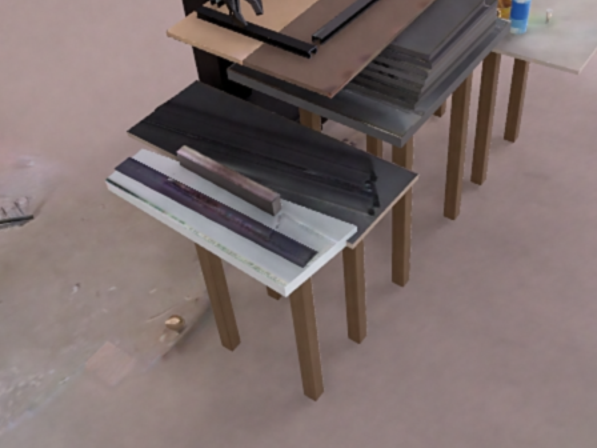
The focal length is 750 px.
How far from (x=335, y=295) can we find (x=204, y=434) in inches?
26.61

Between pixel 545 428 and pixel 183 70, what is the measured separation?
2.453m

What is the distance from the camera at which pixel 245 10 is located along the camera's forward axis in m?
2.290

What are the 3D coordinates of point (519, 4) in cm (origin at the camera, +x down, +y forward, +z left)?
(-71.2, 240.6, -71.6)

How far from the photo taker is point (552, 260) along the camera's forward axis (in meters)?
2.737

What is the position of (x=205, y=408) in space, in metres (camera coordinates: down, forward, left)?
(0.596, 2.441, 0.299)

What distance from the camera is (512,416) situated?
2330 mm

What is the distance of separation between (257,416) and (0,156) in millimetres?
1854

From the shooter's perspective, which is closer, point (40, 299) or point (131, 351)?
point (131, 351)

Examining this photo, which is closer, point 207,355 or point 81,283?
point 207,355

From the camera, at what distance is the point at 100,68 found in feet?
12.685

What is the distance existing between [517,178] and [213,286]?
1.414 meters

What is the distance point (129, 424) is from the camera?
2.425m

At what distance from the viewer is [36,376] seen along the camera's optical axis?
258.3 cm

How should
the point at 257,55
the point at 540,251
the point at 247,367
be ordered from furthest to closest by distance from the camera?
the point at 540,251 > the point at 247,367 > the point at 257,55

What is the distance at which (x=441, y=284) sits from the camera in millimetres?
2705

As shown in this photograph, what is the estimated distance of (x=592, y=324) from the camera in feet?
8.313
